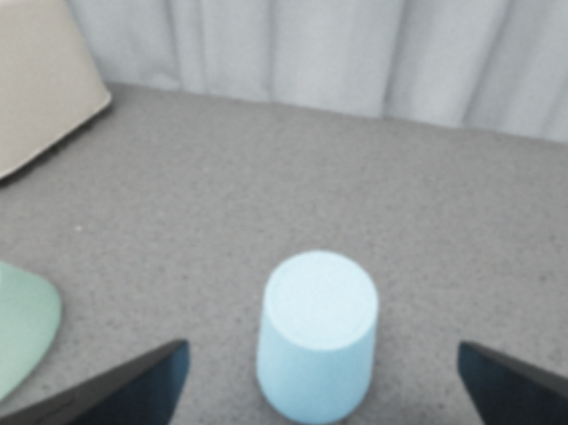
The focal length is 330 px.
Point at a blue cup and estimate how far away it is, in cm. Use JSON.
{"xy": [308, 305], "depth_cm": 15.7}
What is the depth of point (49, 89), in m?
0.360
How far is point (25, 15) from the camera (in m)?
0.325
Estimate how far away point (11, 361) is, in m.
0.196
